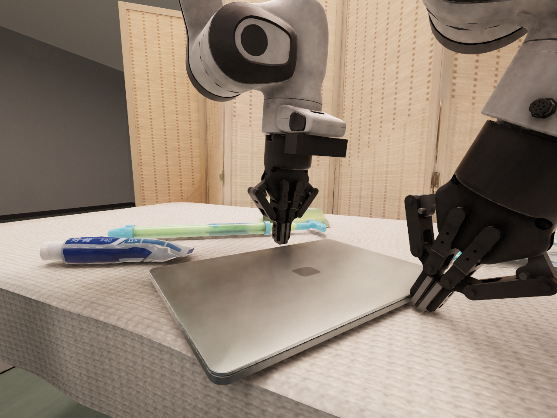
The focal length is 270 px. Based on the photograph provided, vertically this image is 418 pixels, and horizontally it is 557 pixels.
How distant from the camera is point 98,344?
256 millimetres

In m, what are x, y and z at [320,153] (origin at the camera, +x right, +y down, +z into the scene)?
(0.055, -0.074, 0.364)

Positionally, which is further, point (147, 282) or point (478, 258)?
point (147, 282)

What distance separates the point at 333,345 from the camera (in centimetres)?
21.3

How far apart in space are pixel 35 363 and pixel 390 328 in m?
0.39

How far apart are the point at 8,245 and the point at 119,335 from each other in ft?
1.29

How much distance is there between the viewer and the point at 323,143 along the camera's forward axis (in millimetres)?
363

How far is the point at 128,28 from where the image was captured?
1.43m

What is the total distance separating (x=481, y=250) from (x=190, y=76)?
0.43 meters

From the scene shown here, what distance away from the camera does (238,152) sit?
1.16 meters

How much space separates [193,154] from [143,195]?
0.37 meters

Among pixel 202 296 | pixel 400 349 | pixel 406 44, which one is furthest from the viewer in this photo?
pixel 406 44

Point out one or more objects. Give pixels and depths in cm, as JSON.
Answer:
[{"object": "gray laptop", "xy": [240, 305], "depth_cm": 24.3}]

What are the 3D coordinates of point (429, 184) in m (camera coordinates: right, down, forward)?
(0.455, -0.073, 0.830)

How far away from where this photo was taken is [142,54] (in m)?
1.46

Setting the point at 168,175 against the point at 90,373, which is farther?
the point at 168,175

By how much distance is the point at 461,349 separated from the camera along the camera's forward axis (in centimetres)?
21.1

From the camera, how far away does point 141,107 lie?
1.49 m
